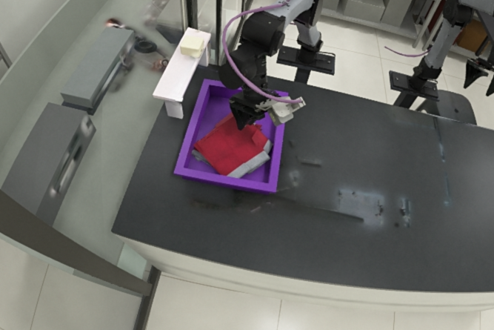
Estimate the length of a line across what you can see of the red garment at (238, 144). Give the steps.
Real size ≈ 19.3 cm
Opposite edges: (211, 166), (262, 126)
Size in the image = √((262 − 211)² + (166 − 126)²) = 65 px
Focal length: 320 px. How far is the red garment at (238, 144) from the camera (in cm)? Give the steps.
Distance = focal length × real size ÷ size in the image = 320 × 19.3 ÷ 65 = 95.0 cm
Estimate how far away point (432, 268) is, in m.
0.790
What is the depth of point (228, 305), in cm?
133.9
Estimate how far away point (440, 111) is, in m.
1.501
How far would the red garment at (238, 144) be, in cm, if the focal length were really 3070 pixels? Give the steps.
Distance = focal length × real size ÷ size in the image = 3070 × 19.3 ÷ 65 = 911.6 cm
